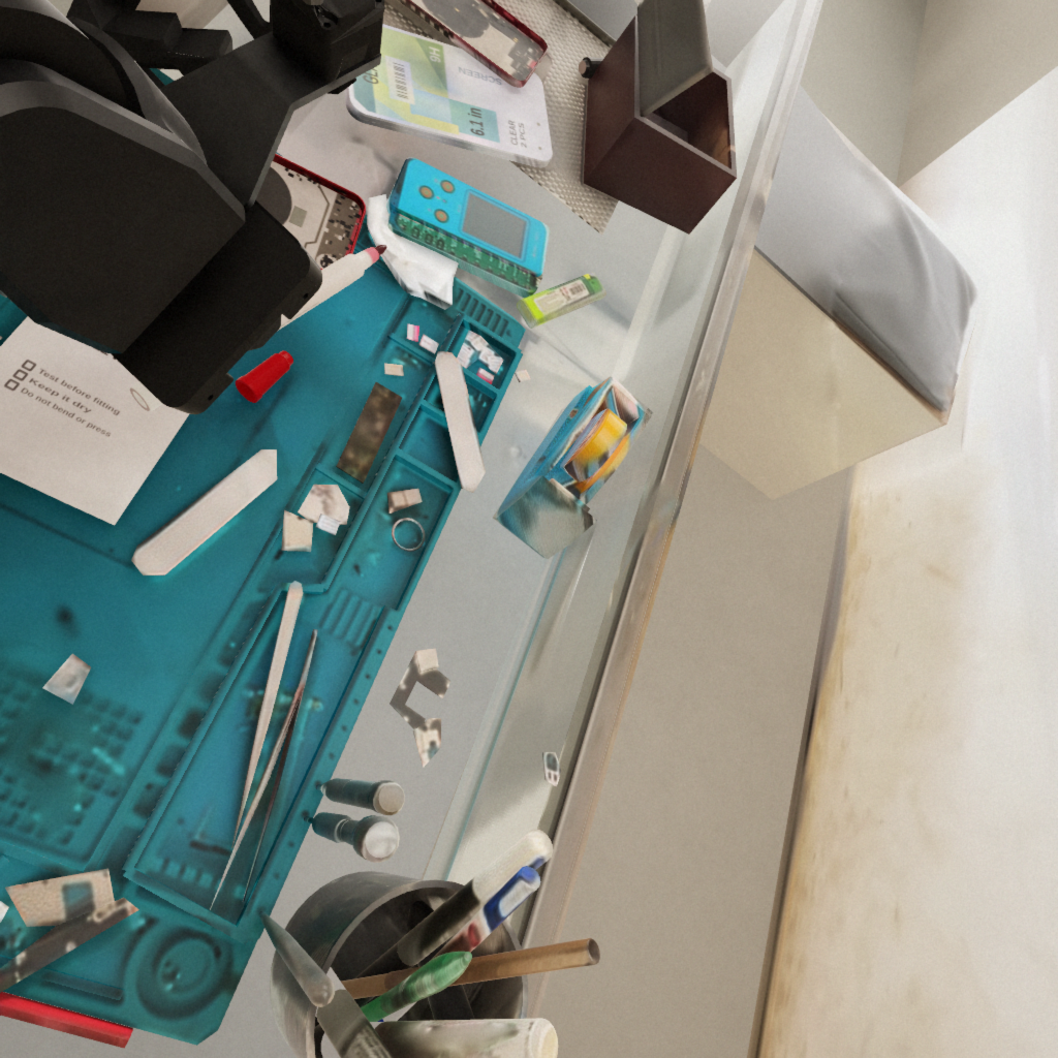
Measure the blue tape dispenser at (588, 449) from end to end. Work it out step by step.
Real size ≈ 12.2 cm
Edges: (527, 545), (627, 389)
Apparent size = sqrt((627 - 527)^2 + (545 - 389)^2) = 185 px
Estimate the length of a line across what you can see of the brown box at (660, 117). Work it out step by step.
Real size ≈ 12.4 cm
Edges: (586, 117), (733, 117)
Apparent size = 733 - 586 = 147 px
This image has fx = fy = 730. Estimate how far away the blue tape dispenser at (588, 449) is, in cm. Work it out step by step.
Depth = focal length * real size / apparent size = 730 * 12.2 / 185 = 48.1 cm
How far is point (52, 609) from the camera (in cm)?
35.3
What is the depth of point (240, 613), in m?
0.392
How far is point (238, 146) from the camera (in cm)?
22.6
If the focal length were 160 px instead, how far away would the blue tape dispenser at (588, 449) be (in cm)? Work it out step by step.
Depth = focal length * real size / apparent size = 160 * 12.2 / 185 = 10.6 cm
